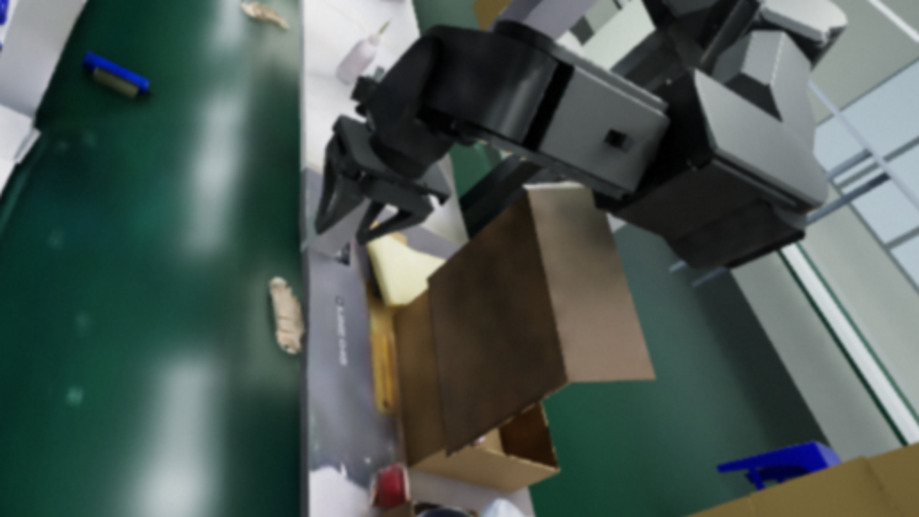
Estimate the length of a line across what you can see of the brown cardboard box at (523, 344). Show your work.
Real size: about 29.3 cm
Edge pixels: (407, 457), (618, 254)
Size in the image = sqrt((618 - 407)^2 + (457 - 254)^2) = 293 px
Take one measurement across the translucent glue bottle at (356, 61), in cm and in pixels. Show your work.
Real size: about 7.6 cm
Edge pixels: (341, 81), (370, 44)
Size in the image = sqrt((370 - 341)^2 + (81 - 44)^2) = 47 px
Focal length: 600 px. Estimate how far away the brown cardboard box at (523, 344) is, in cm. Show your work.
Depth = focal length * real size / size in the image = 600 * 29.3 / 293 = 60.0 cm
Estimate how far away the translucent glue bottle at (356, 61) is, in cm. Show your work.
Depth = focal length * real size / size in the image = 600 * 7.6 / 47 = 97.0 cm
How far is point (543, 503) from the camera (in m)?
1.984
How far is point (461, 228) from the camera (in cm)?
100.1
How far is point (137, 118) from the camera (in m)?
0.672
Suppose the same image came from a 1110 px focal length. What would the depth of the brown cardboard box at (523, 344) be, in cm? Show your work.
Depth = focal length * real size / size in the image = 1110 * 29.3 / 293 = 111.0 cm
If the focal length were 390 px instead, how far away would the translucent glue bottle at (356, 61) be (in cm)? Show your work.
Depth = focal length * real size / size in the image = 390 * 7.6 / 47 = 63.1 cm
